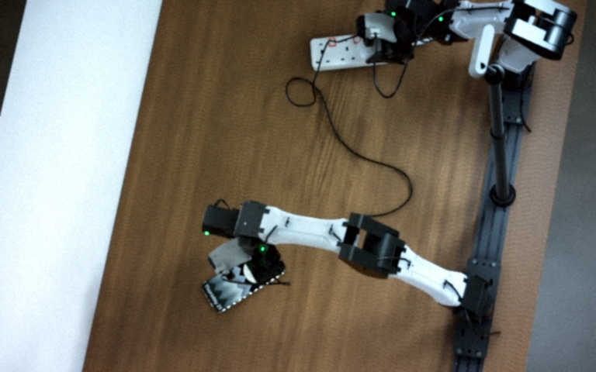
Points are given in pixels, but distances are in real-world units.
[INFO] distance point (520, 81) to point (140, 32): 79 centimetres
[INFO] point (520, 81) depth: 445 centimetres
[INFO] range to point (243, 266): 450 centimetres
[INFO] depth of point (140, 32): 453 centimetres
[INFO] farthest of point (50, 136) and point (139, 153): point (139, 153)
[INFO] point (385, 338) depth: 444 centimetres
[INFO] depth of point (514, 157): 449 centimetres
